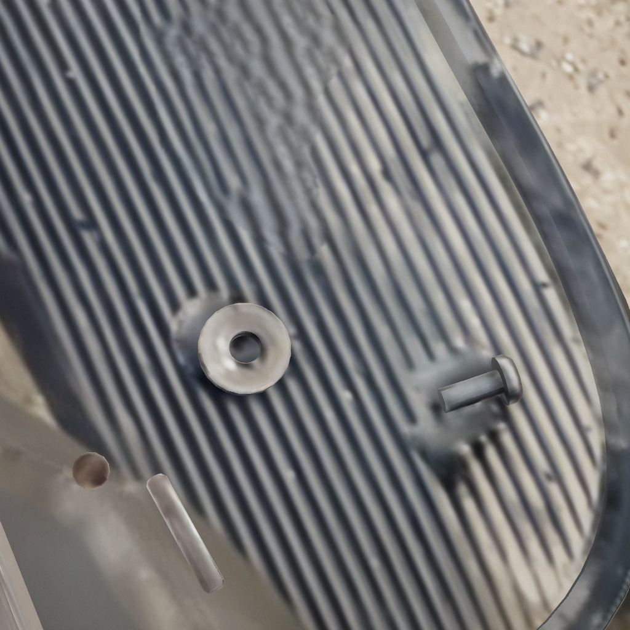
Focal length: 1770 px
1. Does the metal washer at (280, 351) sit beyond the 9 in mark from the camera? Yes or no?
Yes
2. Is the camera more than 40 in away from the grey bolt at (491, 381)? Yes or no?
No
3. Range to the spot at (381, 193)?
16.9 in
